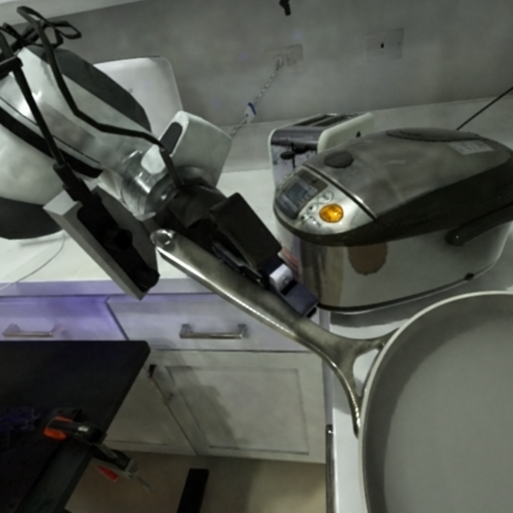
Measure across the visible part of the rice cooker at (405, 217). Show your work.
Physical span ≈ 22.6 cm
Opposite edges: (381, 131), (428, 295)
Apparent span = √((428 − 381)² + (295 − 131)²) = 171 px
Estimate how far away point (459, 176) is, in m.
0.319
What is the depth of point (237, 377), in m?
0.769
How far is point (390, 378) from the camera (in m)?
0.245
